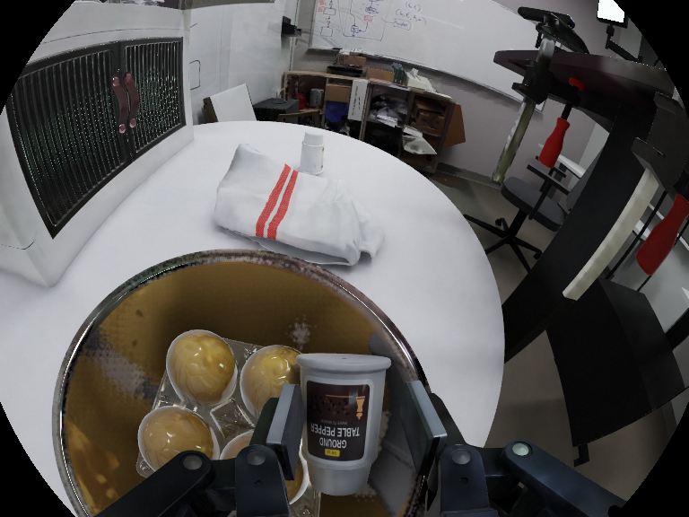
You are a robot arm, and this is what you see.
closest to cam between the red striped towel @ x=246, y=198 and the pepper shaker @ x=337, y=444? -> the pepper shaker
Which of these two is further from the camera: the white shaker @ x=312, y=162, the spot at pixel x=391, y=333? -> the white shaker @ x=312, y=162
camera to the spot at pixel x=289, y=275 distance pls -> 0.152 metres
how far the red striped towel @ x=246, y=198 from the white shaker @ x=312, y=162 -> 0.161 metres
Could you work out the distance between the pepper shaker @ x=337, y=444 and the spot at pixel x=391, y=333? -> 0.061 metres
